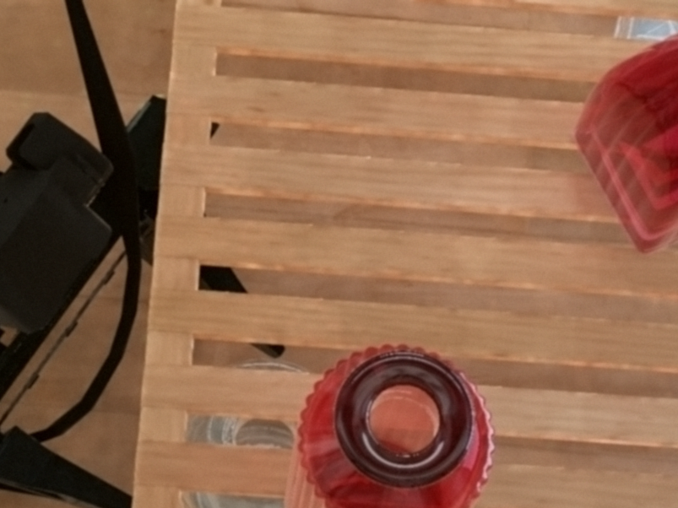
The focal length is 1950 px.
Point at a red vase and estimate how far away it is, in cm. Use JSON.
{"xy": [406, 413], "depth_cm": 58.6}
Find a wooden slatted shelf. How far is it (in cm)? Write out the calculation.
Location: (181, 201)
Opposite edges: (146, 324), (674, 324)
Size in pixels = 674 - 146 = 528 px
Physical size ~ 17.7 cm
Distance = focal length * physical size / size in pixels = 1950 * 17.7 / 528 = 65.4 cm
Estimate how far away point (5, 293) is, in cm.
66.0
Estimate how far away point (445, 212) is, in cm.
84.1
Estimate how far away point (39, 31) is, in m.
0.854
